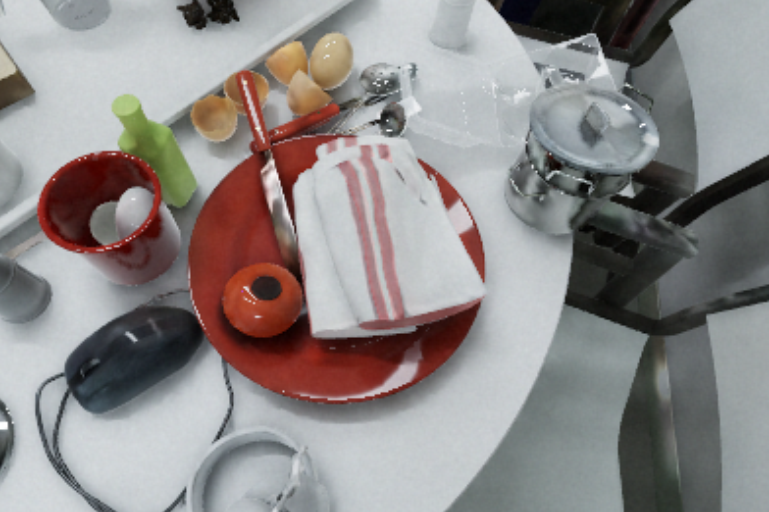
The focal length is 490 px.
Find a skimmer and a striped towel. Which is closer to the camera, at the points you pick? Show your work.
Skimmer: pixel (365, 81), depth: about 52.7 cm
Striped towel: pixel (371, 199), depth: about 37.5 cm
Comparison: 37.5 < 52.7
Answer: striped towel
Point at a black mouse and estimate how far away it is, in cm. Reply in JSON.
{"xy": [114, 365], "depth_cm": 36.6}
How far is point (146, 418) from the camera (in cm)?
38.7
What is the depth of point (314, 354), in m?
0.400
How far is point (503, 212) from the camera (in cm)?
47.2
